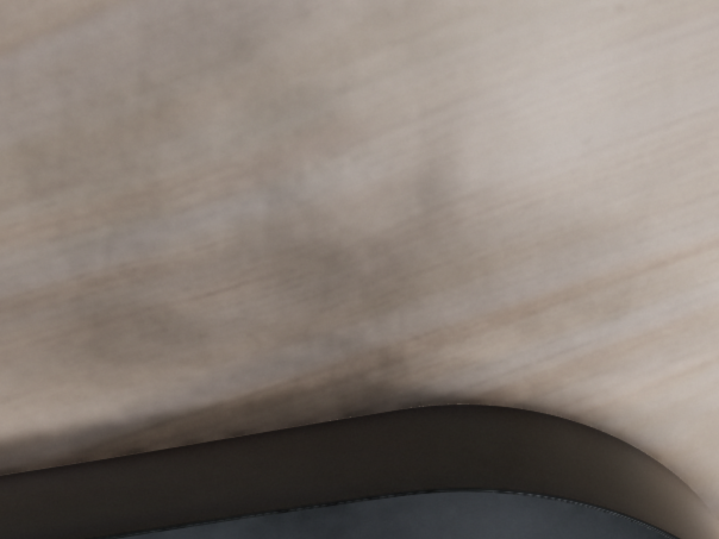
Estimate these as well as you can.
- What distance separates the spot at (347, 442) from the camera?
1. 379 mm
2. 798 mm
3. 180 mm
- 3
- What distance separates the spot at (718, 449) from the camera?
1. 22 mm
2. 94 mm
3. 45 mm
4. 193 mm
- 4
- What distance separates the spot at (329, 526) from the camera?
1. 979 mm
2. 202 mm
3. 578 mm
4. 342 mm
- 2
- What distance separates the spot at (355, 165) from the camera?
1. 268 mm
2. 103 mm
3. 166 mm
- 3
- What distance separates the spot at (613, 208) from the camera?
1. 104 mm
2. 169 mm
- 2
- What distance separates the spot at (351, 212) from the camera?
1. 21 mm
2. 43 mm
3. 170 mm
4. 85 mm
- 3
